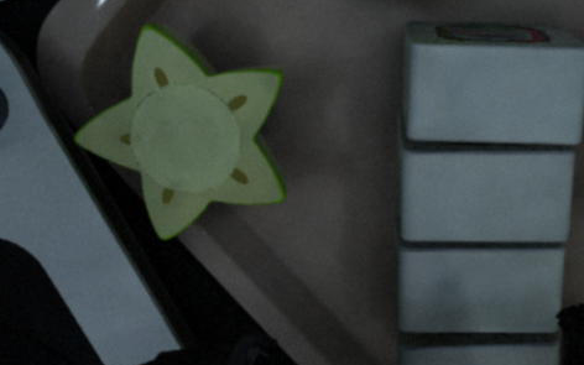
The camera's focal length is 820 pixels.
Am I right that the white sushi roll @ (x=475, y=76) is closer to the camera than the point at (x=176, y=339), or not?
yes
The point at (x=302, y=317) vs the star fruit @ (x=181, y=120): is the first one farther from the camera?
yes
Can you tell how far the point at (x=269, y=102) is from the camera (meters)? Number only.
0.182
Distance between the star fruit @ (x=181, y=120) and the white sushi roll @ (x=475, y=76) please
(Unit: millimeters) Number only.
66
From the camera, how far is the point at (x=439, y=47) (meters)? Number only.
0.169
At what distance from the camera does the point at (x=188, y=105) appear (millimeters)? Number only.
184
